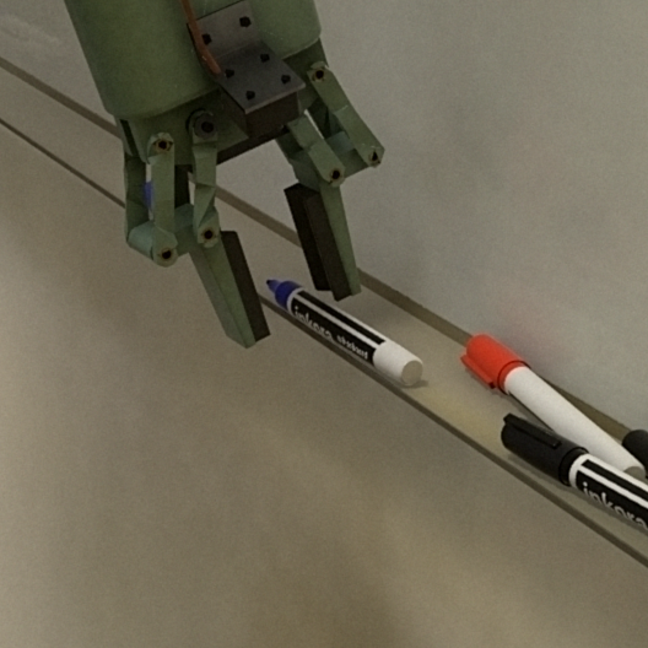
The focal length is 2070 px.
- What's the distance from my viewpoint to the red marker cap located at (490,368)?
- 83.1 cm.
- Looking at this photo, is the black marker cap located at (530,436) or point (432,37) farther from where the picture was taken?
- Point (432,37).
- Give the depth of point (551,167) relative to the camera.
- 80.9 cm.
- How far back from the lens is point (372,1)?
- 92.1 cm.
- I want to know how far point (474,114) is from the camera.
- 85.6 cm.
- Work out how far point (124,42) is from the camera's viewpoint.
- 80.3 cm.
